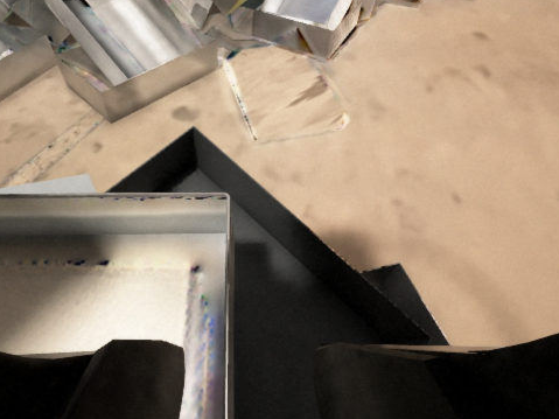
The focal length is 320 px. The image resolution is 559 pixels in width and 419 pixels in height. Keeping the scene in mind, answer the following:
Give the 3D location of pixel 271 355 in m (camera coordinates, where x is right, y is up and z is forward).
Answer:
(-0.010, -0.095, 0.229)

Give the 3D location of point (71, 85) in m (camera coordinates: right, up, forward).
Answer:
(-0.310, 0.182, 0.415)

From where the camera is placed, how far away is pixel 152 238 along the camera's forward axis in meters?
0.16

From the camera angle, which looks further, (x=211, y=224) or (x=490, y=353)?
(x=211, y=224)

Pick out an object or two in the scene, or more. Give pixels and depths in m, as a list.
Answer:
- box [105, 32]: 0.434 m

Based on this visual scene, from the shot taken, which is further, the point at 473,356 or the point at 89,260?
the point at 89,260

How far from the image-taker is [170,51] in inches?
18.77

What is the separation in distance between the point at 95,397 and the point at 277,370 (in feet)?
0.69

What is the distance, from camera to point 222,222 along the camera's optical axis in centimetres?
15.3

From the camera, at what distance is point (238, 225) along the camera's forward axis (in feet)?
0.83

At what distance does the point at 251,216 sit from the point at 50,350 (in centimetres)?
15.3

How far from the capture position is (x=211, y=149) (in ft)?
0.73

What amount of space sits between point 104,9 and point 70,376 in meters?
0.59

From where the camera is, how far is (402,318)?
0.724ft

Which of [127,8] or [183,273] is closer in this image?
[183,273]

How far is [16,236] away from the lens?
0.15 m

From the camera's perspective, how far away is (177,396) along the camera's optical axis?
82 millimetres

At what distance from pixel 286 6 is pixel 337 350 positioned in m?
0.65
